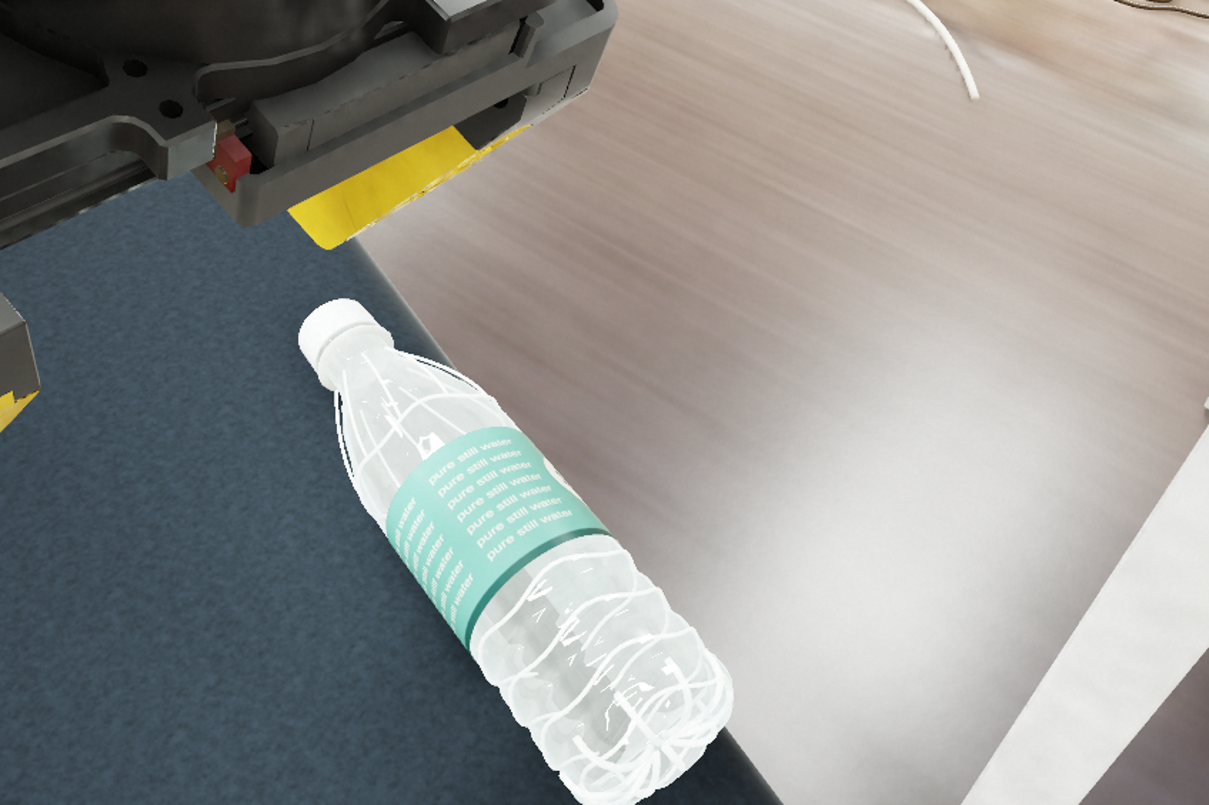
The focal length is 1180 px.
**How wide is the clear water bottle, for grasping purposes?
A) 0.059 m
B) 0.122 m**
A

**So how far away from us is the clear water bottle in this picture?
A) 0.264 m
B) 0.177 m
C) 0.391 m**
C

